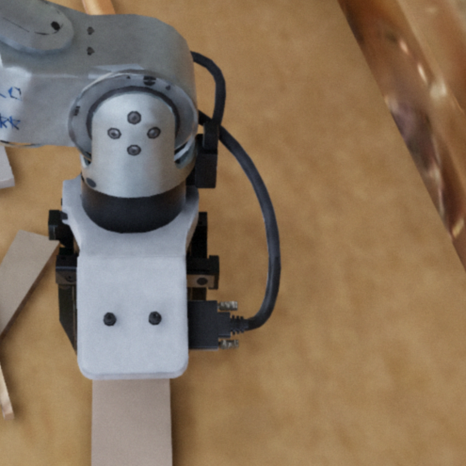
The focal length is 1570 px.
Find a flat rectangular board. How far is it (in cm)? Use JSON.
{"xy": [144, 433], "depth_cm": 79.5}
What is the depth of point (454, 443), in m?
0.825
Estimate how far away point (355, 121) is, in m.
0.939
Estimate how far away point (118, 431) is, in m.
0.795
